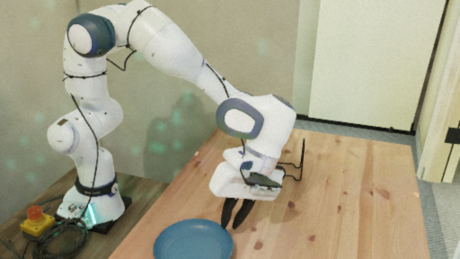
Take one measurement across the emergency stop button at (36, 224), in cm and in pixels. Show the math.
Actual size: about 7.1 cm
Edge pixels: (27, 214), (43, 232)
Apparent size = sqrt((43 - 27)^2 + (232 - 214)^2) = 24 px
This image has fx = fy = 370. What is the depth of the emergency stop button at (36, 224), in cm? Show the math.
Distance from the camera = focal length * actual size / apparent size = 370 * 7.1 / 24 = 109.5 cm
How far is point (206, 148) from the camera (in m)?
1.381
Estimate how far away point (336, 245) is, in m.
0.947
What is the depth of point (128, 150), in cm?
186.7
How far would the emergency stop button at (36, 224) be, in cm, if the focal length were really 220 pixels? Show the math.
Distance from the camera = focal length * actual size / apparent size = 220 * 7.1 / 24 = 65.1 cm
